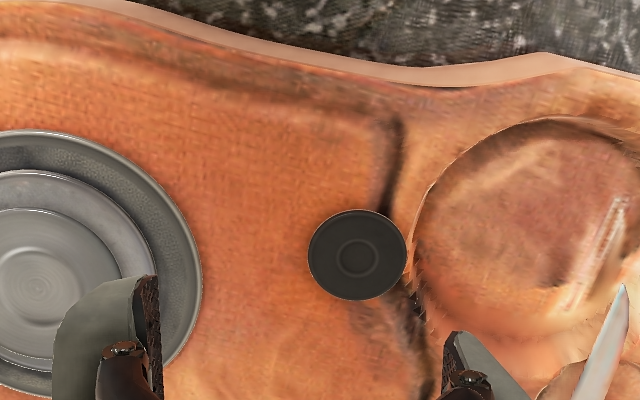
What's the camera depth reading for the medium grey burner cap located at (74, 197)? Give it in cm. 26.4
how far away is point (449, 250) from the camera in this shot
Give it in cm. 30.5
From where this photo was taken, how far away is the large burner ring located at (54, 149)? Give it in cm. 26.1
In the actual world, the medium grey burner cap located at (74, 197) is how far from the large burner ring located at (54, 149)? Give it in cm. 2.2
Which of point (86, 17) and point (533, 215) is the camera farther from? point (533, 215)
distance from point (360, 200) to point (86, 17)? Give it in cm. 13.5
